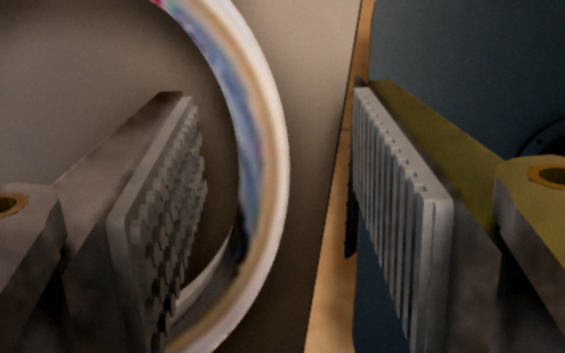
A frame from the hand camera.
How far is the white tape roll at 231,278 from me, looking through this camera? Use cm. Format: JSON

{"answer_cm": 10.1}

Of the two, pixel 522,57 and pixel 305,21, which one is farther back? Format: JSON

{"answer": "pixel 522,57"}

Pixel 522,57 to the white tape roll at 231,278, how far? Use cm. Format: JSON

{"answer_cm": 61.1}

Identify the one closer to the camera: pixel 262,331 or pixel 264,142. Format: JSON

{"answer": "pixel 264,142"}

Depth-wise, pixel 203,345 or pixel 86,167: which comes first? Format: JSON

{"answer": "pixel 86,167"}

From the camera, how far is pixel 220,106? Use cm. Format: JSON

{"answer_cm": 12.0}

